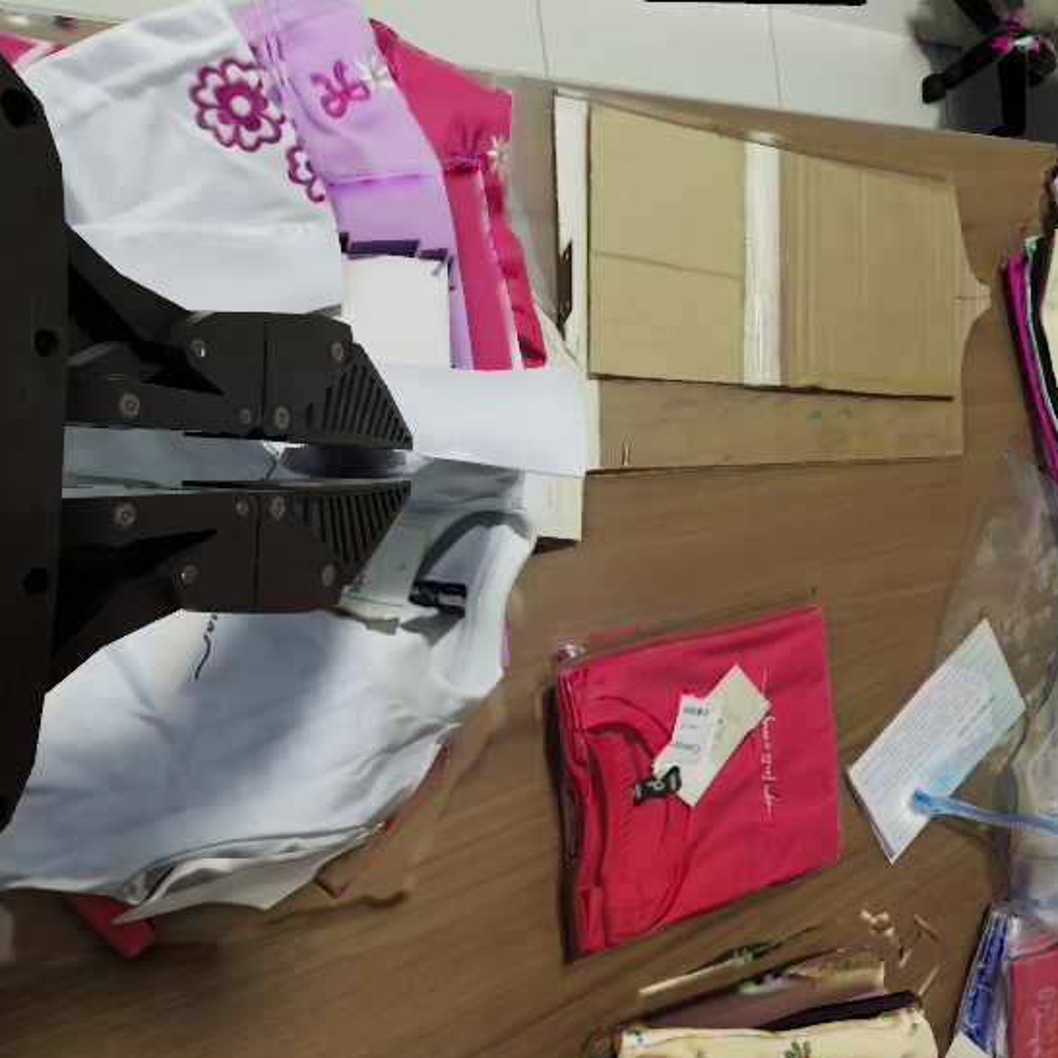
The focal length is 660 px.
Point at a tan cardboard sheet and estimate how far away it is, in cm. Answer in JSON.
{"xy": [820, 307], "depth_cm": 54.3}
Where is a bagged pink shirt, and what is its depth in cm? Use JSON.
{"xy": [727, 777], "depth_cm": 47.4}
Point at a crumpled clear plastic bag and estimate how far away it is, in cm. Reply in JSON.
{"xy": [1057, 869], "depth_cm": 60.7}
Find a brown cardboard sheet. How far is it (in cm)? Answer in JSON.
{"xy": [785, 433], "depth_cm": 52.9}
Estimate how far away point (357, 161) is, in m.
0.332
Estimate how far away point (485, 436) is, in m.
0.231
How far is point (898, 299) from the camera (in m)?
0.580
